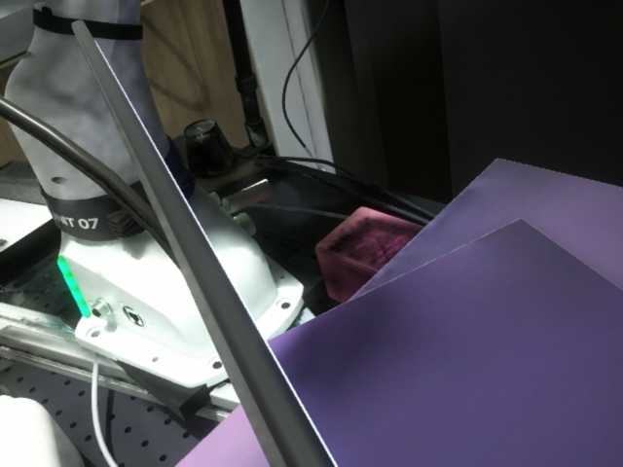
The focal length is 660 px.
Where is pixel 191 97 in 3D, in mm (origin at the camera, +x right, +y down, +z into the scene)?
(-241, -272, 1321)

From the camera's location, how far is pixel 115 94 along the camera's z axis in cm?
21.5

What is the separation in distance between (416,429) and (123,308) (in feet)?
0.974

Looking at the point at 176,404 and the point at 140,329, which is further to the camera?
the point at 140,329

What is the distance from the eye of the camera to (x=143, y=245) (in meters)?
0.527

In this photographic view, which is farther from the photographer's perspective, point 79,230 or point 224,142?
point 224,142

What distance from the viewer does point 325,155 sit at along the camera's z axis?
5.534 feet

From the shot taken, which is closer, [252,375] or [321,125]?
[252,375]

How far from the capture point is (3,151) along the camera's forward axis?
1.095m

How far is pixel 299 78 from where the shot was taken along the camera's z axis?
1.537 meters

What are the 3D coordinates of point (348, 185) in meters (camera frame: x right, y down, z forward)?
(0.045, -0.059, 0.814)

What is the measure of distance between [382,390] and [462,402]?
47 mm

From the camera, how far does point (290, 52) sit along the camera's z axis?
57.62 inches

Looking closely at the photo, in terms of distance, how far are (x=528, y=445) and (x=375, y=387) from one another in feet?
0.298

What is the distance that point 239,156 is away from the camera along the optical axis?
0.929 m

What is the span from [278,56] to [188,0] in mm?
261

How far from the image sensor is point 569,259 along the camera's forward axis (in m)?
0.437

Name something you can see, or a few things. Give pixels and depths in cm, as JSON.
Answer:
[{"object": "dark cup", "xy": [201, 143], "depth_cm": 88.2}, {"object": "cord", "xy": [409, 203], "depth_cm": 73.7}]
